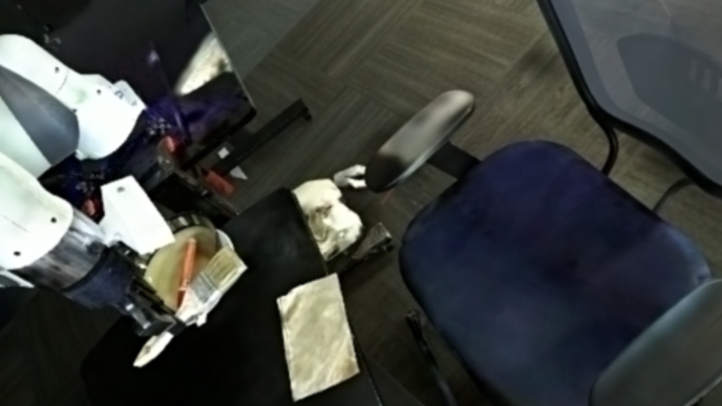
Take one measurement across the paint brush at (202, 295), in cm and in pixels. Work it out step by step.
True size ≈ 11.7 cm
Endpoints: (183, 320), (235, 254)
Apparent size = sqrt((235 - 183)^2 + (320 - 254)^2) = 84 px
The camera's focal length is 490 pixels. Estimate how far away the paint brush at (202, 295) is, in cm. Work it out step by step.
Distance from the camera = focal length * true size / apparent size = 490 * 11.7 / 84 = 68.2 cm
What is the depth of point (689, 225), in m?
1.282
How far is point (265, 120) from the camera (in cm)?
220.5
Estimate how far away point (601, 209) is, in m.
0.894
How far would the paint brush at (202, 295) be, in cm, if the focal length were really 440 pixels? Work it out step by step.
Distance from the camera = focal length * true size / apparent size = 440 * 11.7 / 84 = 61.3 cm
